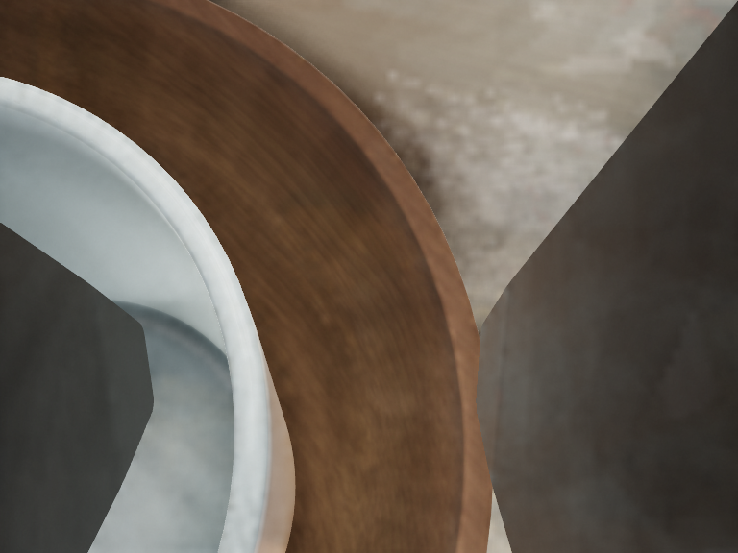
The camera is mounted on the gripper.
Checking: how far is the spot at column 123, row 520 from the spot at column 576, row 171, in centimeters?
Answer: 11.7 cm.
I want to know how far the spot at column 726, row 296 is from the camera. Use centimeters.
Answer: 3.4 cm.
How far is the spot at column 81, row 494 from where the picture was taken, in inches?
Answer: 2.9 in.
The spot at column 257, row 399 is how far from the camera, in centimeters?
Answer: 8.1 cm.
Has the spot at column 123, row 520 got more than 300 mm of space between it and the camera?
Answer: No.
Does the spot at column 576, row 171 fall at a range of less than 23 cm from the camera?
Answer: Yes.
